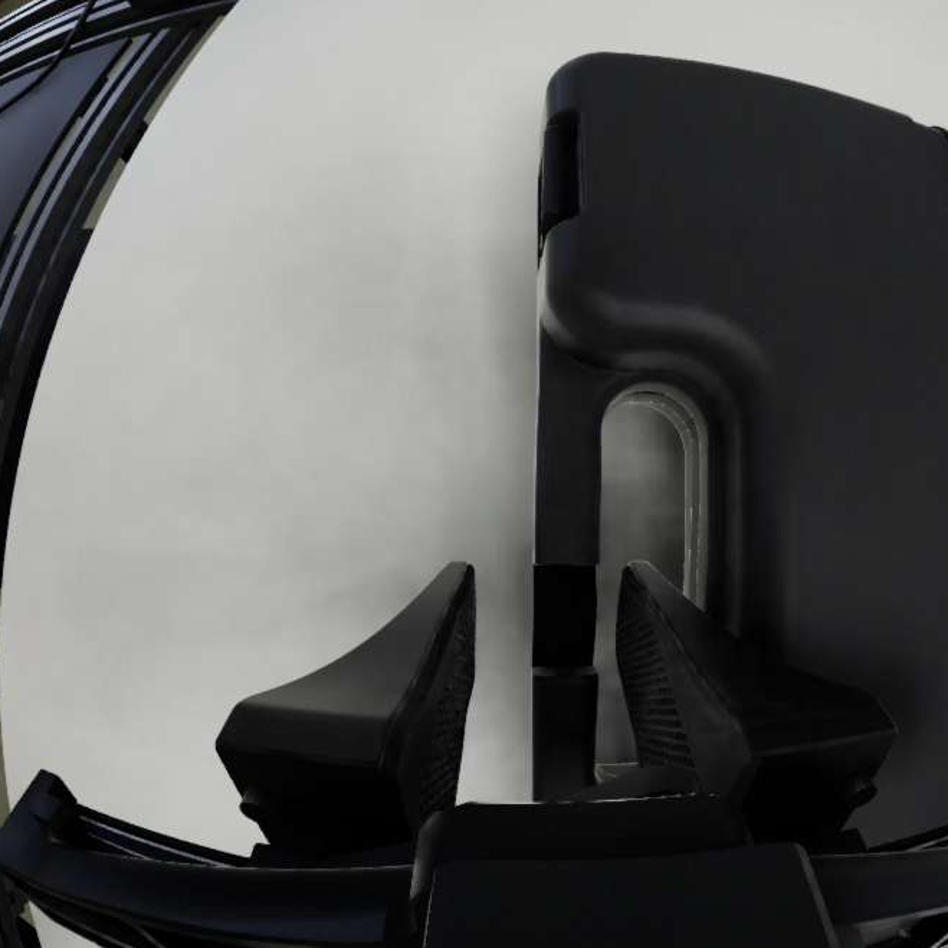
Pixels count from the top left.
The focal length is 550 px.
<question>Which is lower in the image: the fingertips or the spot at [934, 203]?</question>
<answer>the fingertips</answer>
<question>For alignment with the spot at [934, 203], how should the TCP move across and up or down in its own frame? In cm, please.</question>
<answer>right: 9.6 cm and up: 9.7 cm</answer>
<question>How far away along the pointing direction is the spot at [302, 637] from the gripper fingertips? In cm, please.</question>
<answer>1.6 cm</answer>
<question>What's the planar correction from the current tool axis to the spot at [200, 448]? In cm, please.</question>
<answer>left: 10.9 cm and up: 2.4 cm</answer>
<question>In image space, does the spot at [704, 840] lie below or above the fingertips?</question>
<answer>below</answer>
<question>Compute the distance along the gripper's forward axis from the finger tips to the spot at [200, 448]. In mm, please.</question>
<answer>43 mm</answer>
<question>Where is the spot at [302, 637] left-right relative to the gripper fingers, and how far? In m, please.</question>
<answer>left: 0.071 m</answer>
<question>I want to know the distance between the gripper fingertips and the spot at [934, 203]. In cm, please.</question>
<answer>13.7 cm</answer>
